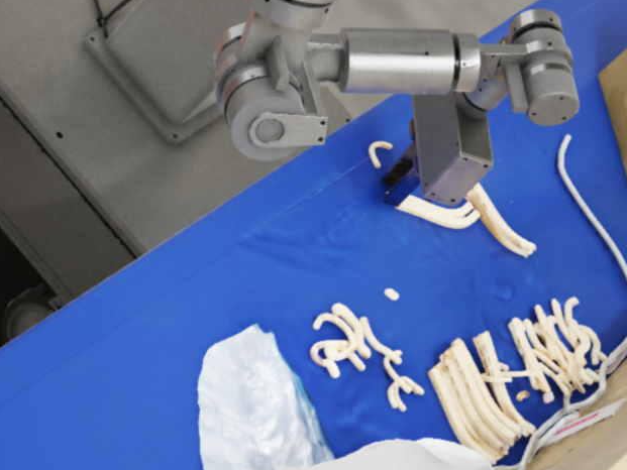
Prompt: Compute the depth of the beige curved bar @ (467, 208) in camera coordinates. Spell it out.
Response: two hundred seventy-two centimetres

Prompt: How far is it from the light grey cable @ (583, 205) over to the beige curved bar @ (467, 208)? Spell it out.
Response: twenty-one centimetres

Prompt: Can you see whether the surface at (437, 146) or the surface at (118, 3) is farther from the camera?
Response: the surface at (118, 3)

Prompt: I'd like to know the distance between the surface at (118, 3) and the surface at (78, 163). Spell it out.
Response: thirty-one centimetres

Prompt: What distance separates the surface at (354, 325) from the surface at (493, 247)? Spell it out.
Response: thirty centimetres

Prompt: Straight-line distance, the surface at (367, 320) to the surface at (145, 397)? Spell it out.
Response: thirty-four centimetres

Prompt: The surface at (78, 163) — depth? Spell it out.
Response: two hundred eighty-eight centimetres

